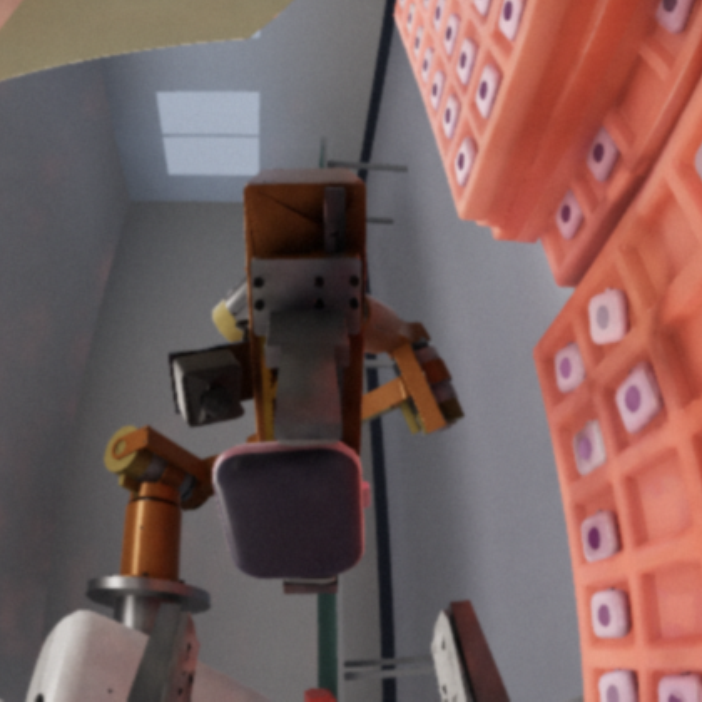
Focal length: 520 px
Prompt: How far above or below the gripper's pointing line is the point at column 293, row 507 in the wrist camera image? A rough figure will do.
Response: up 1 centimeter

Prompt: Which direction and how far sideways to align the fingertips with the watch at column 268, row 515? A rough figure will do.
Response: left 1 centimeter

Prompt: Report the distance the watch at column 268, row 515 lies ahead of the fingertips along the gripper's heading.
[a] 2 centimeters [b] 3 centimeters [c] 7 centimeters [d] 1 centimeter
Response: [b] 3 centimeters

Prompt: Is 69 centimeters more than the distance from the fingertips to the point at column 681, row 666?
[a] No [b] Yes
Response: [b] Yes

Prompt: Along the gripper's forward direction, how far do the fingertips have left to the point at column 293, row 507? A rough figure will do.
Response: 3 centimeters

